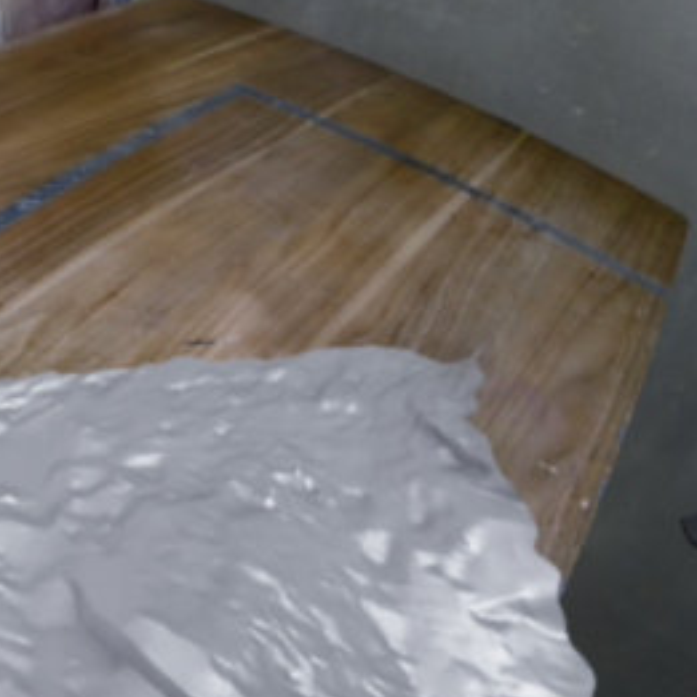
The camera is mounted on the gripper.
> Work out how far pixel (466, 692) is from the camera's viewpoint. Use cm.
About 28.0 cm
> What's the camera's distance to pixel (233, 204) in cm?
About 70.5 cm
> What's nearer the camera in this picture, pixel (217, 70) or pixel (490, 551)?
Pixel (490, 551)
